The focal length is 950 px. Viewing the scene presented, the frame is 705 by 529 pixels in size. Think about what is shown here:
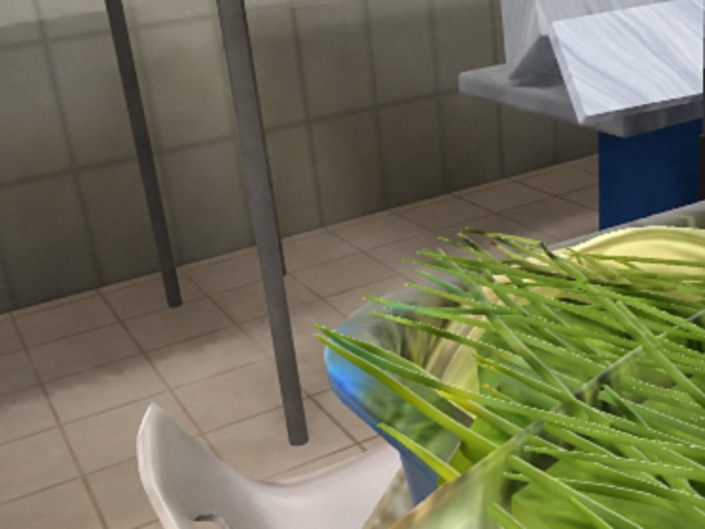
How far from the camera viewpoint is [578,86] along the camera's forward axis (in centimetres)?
126.2

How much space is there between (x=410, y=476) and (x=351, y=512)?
381 millimetres

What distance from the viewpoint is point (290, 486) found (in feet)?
2.406

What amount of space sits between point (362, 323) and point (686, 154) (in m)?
1.261

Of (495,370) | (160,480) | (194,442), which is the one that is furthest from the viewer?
(194,442)

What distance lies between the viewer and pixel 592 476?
8.48 inches

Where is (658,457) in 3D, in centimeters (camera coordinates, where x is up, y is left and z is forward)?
(-4.3, -6.8, 20.7)

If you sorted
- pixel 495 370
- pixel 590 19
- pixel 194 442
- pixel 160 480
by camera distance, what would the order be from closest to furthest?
pixel 495 370 < pixel 160 480 < pixel 194 442 < pixel 590 19

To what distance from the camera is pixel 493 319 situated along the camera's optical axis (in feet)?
0.893

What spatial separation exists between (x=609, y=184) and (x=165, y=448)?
4.017ft

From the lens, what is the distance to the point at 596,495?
0.684 feet

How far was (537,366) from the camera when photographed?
244mm

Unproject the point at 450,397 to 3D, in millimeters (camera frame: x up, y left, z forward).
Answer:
(-33, -25, 239)

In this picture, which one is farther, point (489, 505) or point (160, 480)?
point (160, 480)

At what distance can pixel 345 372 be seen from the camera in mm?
323

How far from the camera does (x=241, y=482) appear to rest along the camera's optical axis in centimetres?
70.3

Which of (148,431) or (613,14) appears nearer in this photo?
(148,431)

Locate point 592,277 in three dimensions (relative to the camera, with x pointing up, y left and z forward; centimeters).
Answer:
(-0.4, -8.0, 31.2)

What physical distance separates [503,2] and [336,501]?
1106 millimetres

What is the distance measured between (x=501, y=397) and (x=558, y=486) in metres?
0.038

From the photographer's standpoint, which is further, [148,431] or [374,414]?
[148,431]

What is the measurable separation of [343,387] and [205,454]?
401 mm

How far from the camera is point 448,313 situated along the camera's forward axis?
0.278 meters
